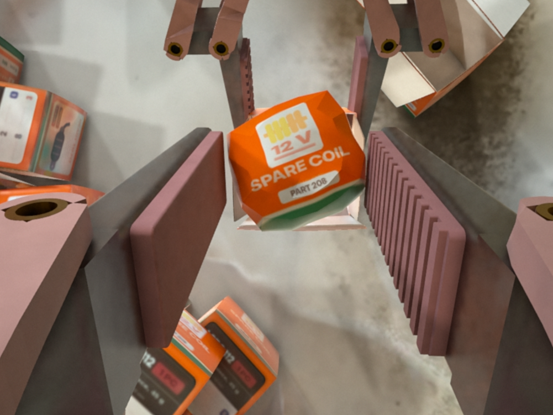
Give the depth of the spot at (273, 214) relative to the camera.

The depth is 10.1 cm.

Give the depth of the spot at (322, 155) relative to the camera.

The depth is 9.9 cm.

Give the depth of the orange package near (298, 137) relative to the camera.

The depth is 9.9 cm.

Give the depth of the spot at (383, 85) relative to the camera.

The depth is 23.6 cm.

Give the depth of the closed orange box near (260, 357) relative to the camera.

The depth is 22.8 cm.

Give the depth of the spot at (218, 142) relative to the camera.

The depth is 9.9 cm.

